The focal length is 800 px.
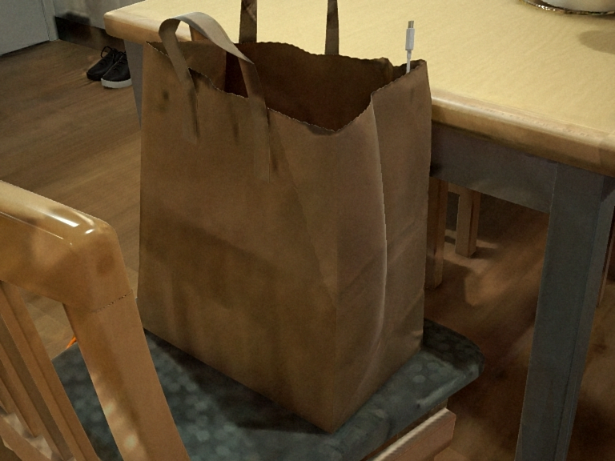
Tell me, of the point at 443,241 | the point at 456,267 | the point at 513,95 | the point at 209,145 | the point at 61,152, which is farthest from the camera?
the point at 61,152

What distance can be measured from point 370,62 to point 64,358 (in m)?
0.509

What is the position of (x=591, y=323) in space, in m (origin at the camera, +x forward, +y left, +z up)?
(0.901, -0.321, -0.106)

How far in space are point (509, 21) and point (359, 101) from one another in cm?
34.4

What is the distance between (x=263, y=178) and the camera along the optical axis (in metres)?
0.719

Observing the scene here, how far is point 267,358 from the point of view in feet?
2.758

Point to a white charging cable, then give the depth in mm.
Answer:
(410,44), 750 mm

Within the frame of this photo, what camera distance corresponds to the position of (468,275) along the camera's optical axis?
1875 mm

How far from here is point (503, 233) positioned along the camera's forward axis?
2.028 meters

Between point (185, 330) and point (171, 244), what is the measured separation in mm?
116

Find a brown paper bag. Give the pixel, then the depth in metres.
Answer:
(322, 242), 0.708 metres

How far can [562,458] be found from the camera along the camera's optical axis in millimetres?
1004

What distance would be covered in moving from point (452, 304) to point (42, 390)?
1.288 m

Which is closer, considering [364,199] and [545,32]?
[364,199]

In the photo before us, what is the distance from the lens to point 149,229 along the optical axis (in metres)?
0.910

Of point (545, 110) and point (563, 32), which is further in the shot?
point (563, 32)

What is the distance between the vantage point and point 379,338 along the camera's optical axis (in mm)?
840

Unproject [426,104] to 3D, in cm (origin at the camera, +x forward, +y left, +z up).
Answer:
(76.4, -11.4, 12.1)

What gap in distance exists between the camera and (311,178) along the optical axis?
68.1cm
